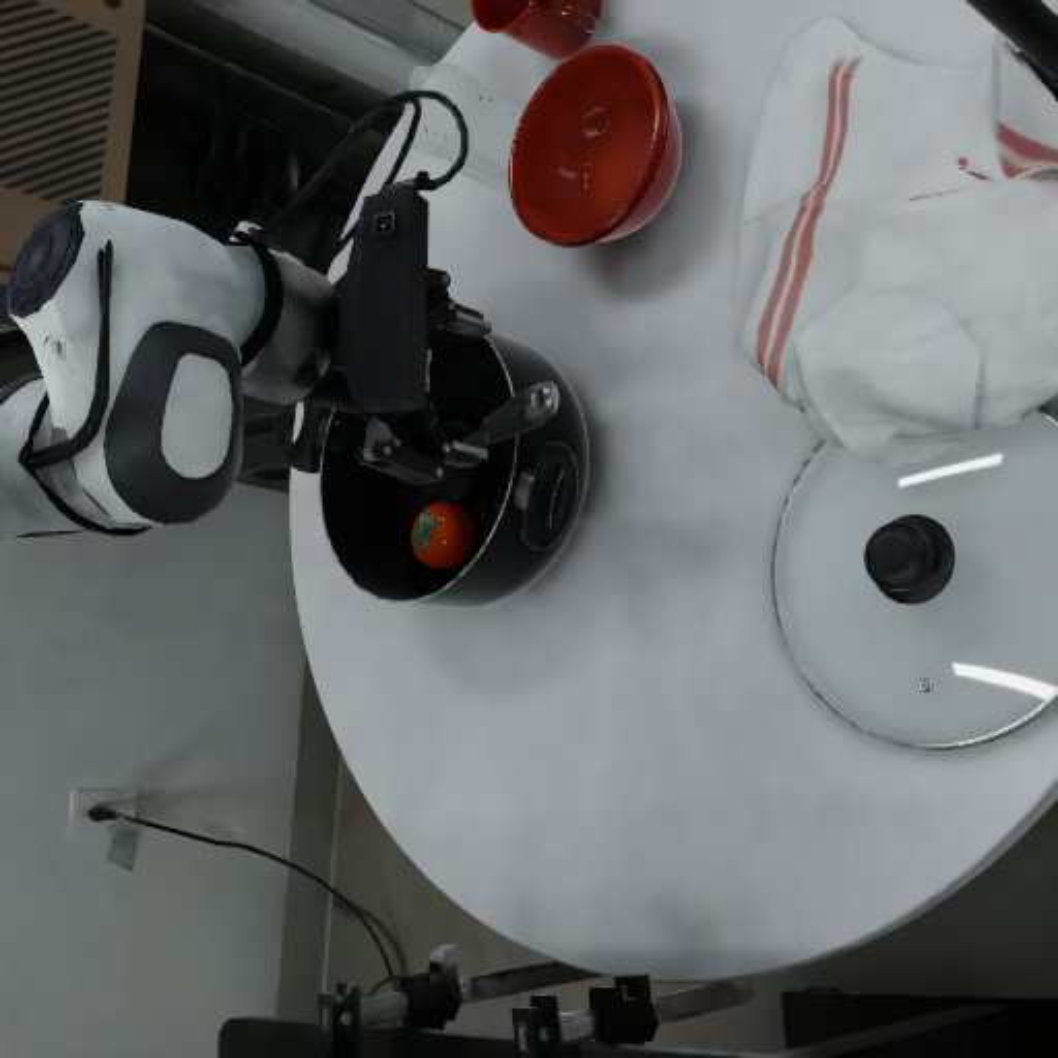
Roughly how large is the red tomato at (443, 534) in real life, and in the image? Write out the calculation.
Real span ≈ 5.8 cm
Edges: (443, 502), (443, 568)
Span in the image = 568 - 502 = 66 px
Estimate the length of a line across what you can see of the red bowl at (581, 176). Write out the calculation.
Real span ≈ 16.2 cm
Edges: (539, 238), (632, 52)
Span in the image = √((632 - 539)² + (238 - 52)²) = 208 px
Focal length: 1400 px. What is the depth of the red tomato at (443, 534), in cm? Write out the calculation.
Depth = focal length · real span / span in the image = 1400 · 5.8 / 66 = 123.0 cm
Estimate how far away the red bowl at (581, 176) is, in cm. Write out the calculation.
Depth = focal length · real span / span in the image = 1400 · 16.2 / 208 = 109.0 cm
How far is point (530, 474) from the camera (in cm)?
108.1
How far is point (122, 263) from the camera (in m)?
0.751
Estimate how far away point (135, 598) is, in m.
2.212
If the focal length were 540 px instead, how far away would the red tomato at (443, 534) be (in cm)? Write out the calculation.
Depth = focal length · real span / span in the image = 540 · 5.8 / 66 = 47.5 cm
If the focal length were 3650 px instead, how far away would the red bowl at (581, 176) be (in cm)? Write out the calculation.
Depth = focal length · real span / span in the image = 3650 · 16.2 / 208 = 284.3 cm
